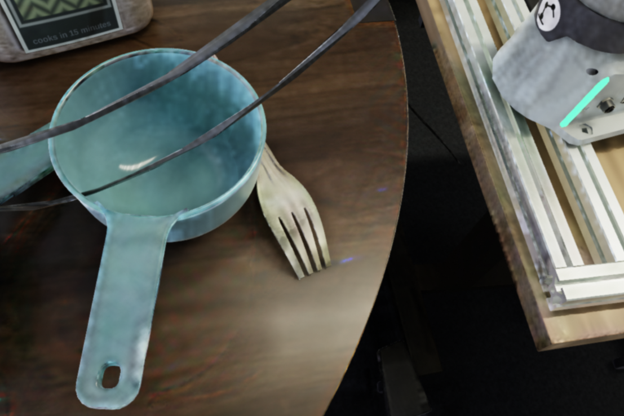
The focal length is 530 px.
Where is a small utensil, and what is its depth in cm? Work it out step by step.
Position in the image: (275, 202)
Edges: (266, 220), (311, 197)
Apparent size = √((311 − 266)² + (220 − 197)²) = 51 px
Actual size ≈ 2.6 cm
Distance from the camera = focal length × actual size / apparent size = 530 × 2.6 / 51 = 27.0 cm
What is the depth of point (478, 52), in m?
0.660
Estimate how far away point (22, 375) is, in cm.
22.9
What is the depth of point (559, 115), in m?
0.589
